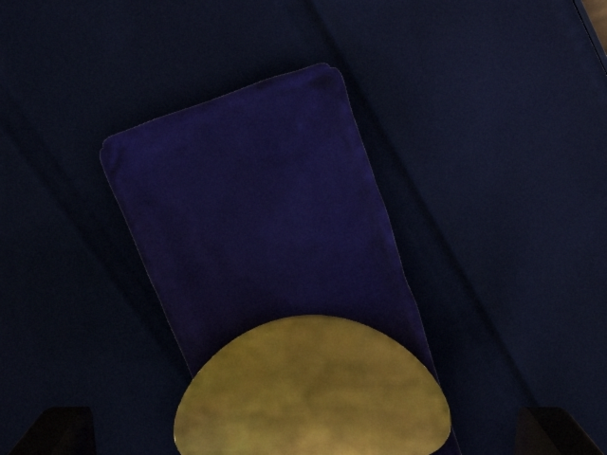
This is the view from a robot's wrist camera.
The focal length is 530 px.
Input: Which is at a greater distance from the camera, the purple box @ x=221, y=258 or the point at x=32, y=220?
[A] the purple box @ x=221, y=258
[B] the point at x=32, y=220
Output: B
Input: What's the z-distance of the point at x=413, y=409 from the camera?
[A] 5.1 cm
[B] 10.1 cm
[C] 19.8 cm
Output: B
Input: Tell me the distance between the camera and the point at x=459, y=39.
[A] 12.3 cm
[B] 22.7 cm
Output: A
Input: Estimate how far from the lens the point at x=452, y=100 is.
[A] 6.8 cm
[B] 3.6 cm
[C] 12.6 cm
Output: C
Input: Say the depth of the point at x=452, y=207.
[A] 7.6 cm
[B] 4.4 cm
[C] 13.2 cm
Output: C
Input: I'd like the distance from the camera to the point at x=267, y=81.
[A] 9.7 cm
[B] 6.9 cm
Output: A
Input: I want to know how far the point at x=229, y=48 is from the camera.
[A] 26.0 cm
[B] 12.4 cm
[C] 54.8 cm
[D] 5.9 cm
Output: B
